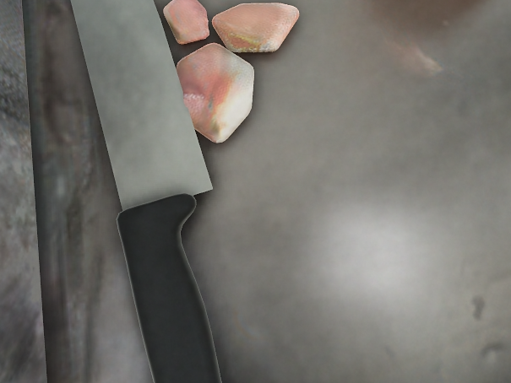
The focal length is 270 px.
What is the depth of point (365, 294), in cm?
15.5
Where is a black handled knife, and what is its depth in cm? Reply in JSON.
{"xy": [181, 364], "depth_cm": 11.7}
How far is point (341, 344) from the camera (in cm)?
14.9
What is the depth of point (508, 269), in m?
0.170
